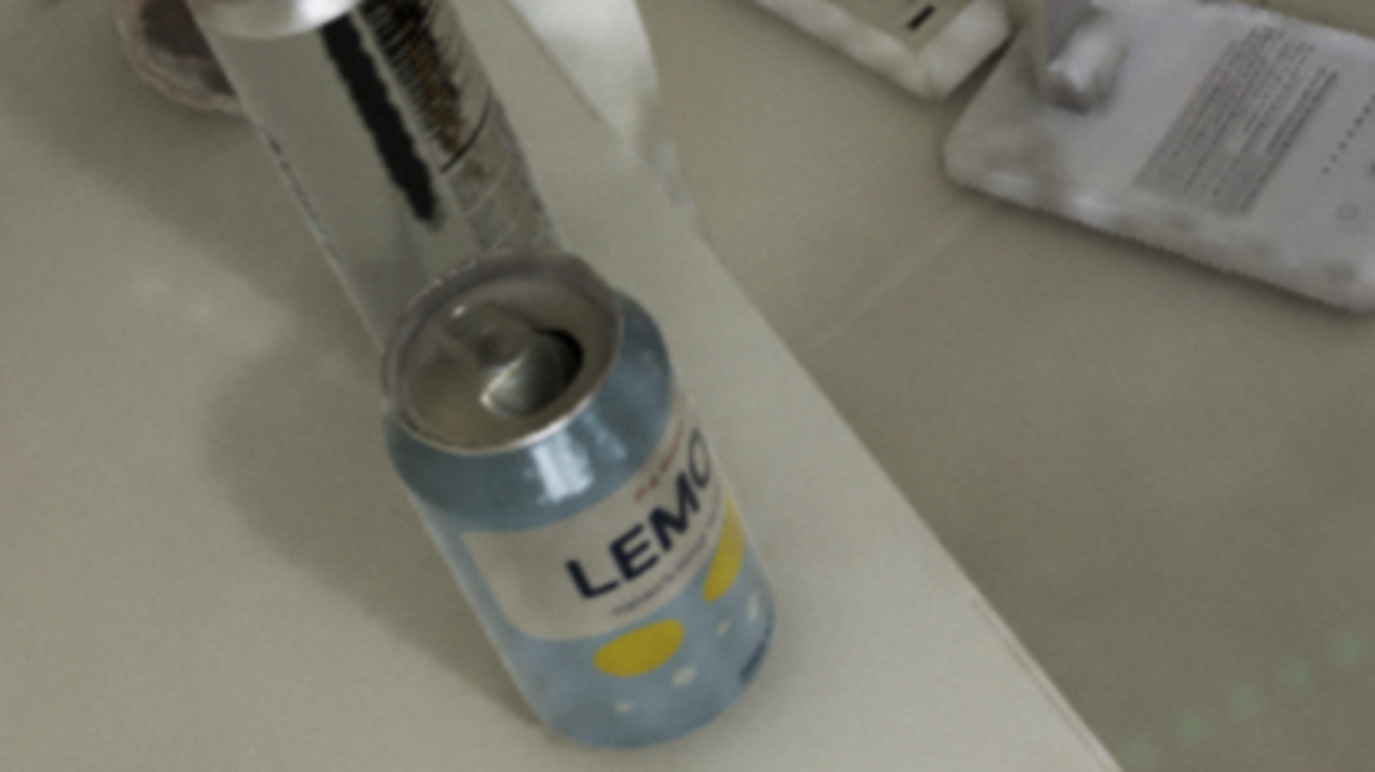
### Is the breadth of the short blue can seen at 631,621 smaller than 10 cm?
Yep

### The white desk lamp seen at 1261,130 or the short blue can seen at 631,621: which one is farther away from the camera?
white desk lamp

